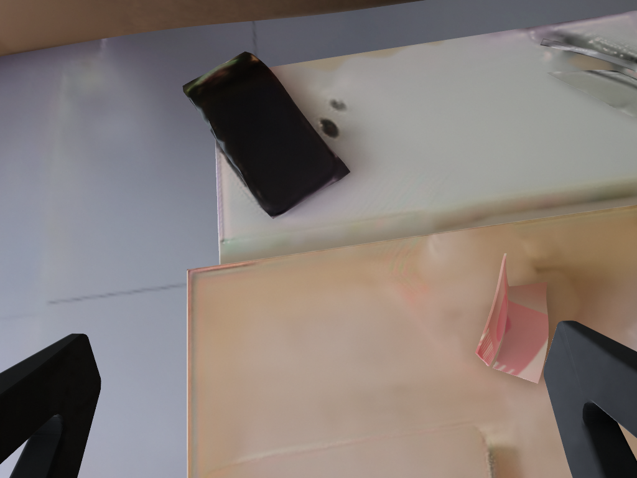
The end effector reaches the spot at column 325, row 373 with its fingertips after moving 0.4 centimeters to the right, 19.9 centimeters down and 18.8 centimeters forward.
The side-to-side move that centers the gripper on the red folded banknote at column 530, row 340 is 14.3 centimeters to the right.
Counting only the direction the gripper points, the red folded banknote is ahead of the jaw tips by 18.7 centimeters.
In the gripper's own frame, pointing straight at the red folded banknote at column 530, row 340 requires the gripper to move down.
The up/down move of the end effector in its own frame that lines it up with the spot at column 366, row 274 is 15.3 centimeters down.
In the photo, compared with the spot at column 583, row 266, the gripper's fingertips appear lower.
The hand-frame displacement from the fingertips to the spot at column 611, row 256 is 21.0 centimeters to the right, 13.2 centimeters down and 23.5 centimeters forward.
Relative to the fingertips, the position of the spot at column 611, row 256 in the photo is higher.
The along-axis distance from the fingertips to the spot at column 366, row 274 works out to 24.2 centimeters.
